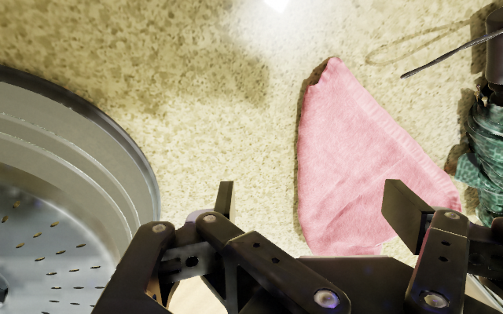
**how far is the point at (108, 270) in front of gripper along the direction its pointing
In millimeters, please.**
26 mm

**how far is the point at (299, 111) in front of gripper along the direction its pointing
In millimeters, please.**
118 mm

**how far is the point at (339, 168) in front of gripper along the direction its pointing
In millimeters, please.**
129 mm

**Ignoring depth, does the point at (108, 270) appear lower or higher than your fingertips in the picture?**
lower

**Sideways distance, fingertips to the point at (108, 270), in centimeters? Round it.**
14 cm left

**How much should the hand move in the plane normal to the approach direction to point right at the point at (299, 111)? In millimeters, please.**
15 mm right, 22 mm up

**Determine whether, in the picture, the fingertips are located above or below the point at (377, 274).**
above

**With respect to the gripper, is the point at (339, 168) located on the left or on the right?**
right

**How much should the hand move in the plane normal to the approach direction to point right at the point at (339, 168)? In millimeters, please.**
60 mm right, 38 mm down

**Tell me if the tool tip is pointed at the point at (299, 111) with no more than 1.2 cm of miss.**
no

